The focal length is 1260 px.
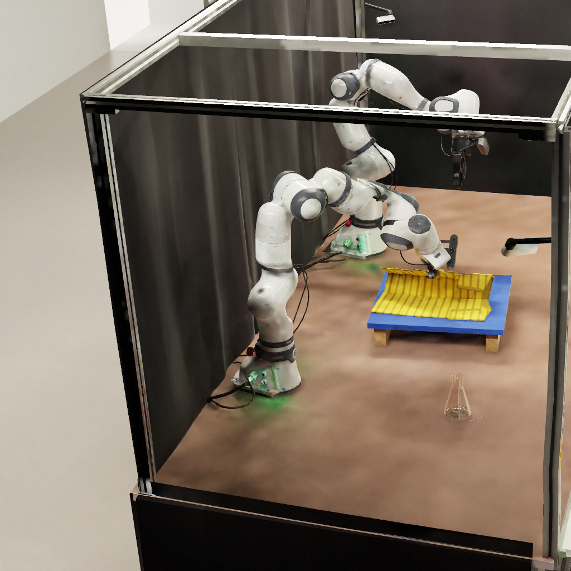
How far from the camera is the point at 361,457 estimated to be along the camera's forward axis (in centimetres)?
375.7

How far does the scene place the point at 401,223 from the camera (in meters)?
4.02

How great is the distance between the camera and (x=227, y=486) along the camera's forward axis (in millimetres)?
3670

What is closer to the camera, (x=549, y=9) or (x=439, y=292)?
(x=439, y=292)

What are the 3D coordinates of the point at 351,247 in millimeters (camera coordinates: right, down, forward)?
(262, -151, 4992)

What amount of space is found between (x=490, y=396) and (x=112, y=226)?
4.657ft

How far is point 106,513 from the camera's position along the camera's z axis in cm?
479.0

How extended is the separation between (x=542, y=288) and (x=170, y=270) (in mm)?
1566

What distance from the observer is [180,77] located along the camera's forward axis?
12.092 feet

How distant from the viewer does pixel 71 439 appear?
5266mm

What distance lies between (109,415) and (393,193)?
6.397 feet

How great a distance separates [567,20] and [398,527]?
253.4 centimetres

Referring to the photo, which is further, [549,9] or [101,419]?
[101,419]

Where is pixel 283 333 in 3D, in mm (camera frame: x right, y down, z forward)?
(-6, 152, 4021)

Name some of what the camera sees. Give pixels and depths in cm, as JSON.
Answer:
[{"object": "clear conical flask", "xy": [459, 410], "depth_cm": 388.2}, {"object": "striped yellow cloth", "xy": [438, 291], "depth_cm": 440.6}, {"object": "board", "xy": [381, 332], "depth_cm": 432.1}]

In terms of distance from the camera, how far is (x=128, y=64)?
10.960ft

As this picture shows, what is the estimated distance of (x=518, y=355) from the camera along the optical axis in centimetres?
422.7

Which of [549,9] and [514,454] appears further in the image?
[549,9]
